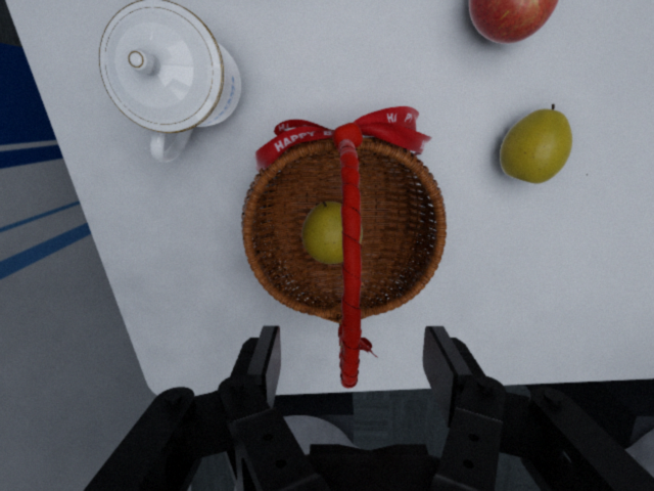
From the viewpoint of this photo, point (368, 396) is 137 centimeters away.
Of the brown wicker basket near (367, 181) and the white mug near (232, 72), nearest the camera position is the white mug.
In this image, the depth of the white lid near (150, 89) is roughly 27 centimeters.
